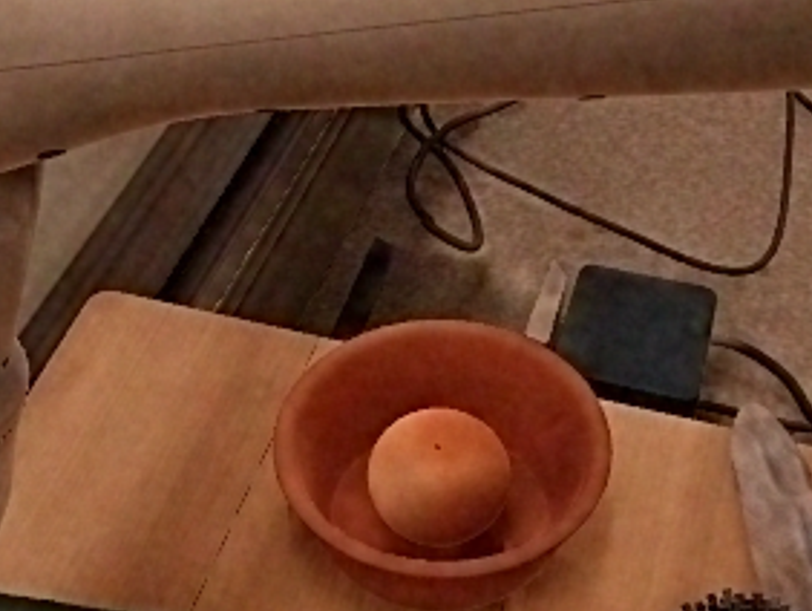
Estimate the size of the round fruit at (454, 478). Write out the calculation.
Physical size ≈ 6.9 cm
Opposite edges: (369, 478), (508, 478)
Apparent size = 508 - 369 = 139 px
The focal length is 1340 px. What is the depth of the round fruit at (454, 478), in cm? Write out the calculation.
Distance from the camera = focal length × physical size / apparent size = 1340 × 6.9 / 139 = 66.5 cm
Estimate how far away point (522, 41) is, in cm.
30.1
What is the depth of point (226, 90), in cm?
30.7
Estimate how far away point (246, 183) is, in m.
1.49
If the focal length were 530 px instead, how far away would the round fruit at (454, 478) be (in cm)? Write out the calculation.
Distance from the camera = focal length × physical size / apparent size = 530 × 6.9 / 139 = 26.3 cm
